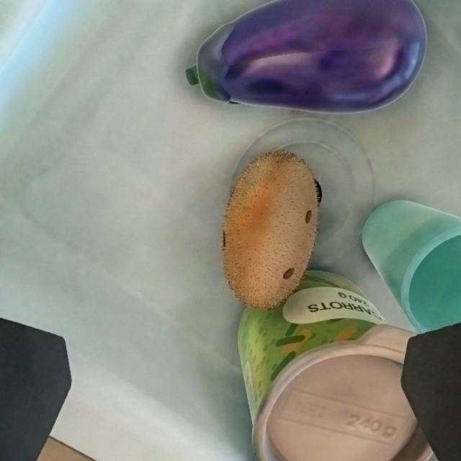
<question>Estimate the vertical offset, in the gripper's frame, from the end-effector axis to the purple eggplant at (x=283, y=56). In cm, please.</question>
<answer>It's 5.2 centimetres up in the gripper's frame.</answer>
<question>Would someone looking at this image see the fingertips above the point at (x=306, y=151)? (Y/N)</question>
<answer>N.</answer>
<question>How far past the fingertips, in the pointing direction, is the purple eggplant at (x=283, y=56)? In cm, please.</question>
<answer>7.5 centimetres forward.</answer>
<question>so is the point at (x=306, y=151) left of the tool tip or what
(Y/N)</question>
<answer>N.</answer>
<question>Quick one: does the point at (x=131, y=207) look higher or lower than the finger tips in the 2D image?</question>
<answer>The point at (x=131, y=207) is higher in the 2D image.</answer>
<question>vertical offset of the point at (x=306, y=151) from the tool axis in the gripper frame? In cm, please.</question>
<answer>Shift 1.5 centimetres up.</answer>
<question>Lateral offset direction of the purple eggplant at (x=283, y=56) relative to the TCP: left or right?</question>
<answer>My answer: right.</answer>
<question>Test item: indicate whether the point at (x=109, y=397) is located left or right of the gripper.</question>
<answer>Confirmed: left.</answer>
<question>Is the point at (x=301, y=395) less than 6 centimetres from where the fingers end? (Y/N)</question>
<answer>N.</answer>
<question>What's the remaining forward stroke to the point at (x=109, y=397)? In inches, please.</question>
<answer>The point at (x=109, y=397) is 1.5 inches ahead.</answer>
